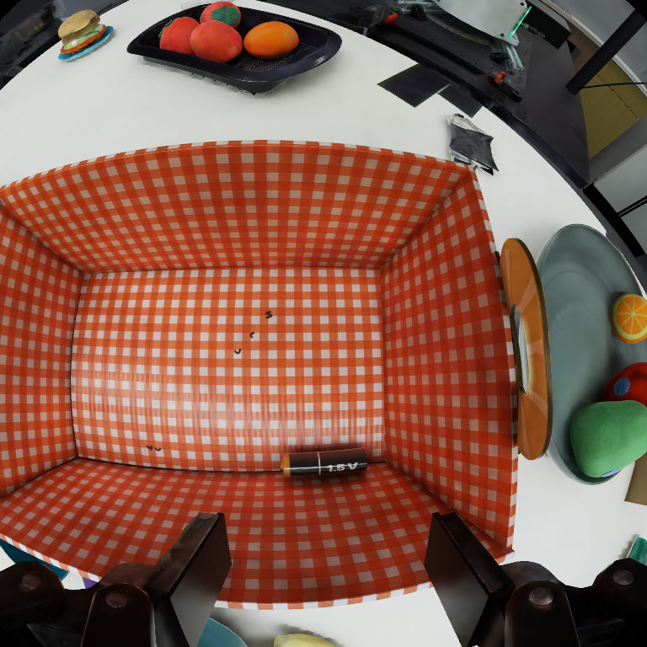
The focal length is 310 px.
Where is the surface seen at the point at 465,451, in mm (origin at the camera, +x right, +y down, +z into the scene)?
(64, 58, 119)

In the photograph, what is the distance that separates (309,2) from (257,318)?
0.542 metres

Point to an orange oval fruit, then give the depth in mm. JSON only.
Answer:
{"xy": [287, 40], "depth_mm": 219}

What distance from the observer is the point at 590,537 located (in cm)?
19.4

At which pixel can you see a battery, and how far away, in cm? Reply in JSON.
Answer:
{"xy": [323, 462], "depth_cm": 16.0}

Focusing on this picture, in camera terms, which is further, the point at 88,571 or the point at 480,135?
the point at 480,135

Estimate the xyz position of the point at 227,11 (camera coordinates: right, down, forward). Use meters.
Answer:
(-0.112, -0.365, 0.210)

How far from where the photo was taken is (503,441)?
102 millimetres

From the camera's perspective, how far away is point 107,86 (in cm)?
21.5

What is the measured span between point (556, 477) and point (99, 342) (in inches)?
15.23

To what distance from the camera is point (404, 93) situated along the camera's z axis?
25.9 centimetres

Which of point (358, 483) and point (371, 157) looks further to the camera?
point (358, 483)

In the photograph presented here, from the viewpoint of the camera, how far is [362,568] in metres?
0.091

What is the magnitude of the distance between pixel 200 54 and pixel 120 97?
10.0 cm

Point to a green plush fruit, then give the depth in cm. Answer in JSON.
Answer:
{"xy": [595, 430], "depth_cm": 17.0}

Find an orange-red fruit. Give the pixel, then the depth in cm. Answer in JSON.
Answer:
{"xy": [221, 37], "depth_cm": 19.6}

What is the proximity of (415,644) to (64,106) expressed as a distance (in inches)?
26.62

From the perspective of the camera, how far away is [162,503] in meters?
0.122

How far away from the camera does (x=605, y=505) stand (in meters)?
0.204

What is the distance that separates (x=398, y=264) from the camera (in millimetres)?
177
